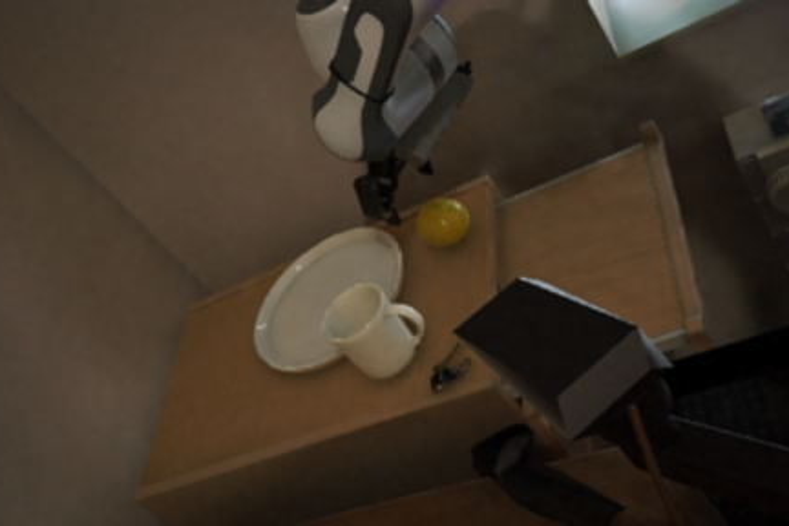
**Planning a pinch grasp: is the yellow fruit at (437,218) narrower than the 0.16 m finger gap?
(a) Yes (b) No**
a

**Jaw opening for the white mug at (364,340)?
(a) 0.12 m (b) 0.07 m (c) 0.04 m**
a

